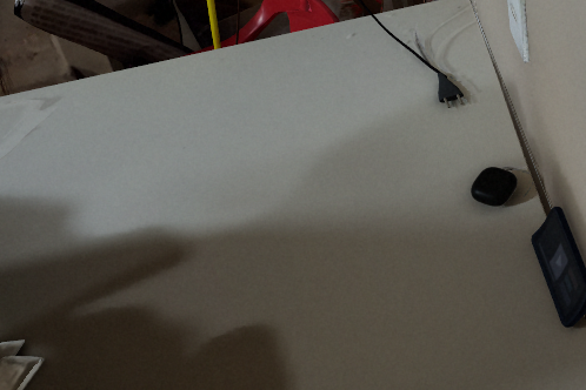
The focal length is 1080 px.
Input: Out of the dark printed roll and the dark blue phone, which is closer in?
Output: The dark blue phone.
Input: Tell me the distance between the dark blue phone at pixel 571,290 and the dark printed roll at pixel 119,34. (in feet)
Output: About 4.9 ft.
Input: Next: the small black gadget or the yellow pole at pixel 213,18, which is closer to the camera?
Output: The small black gadget.
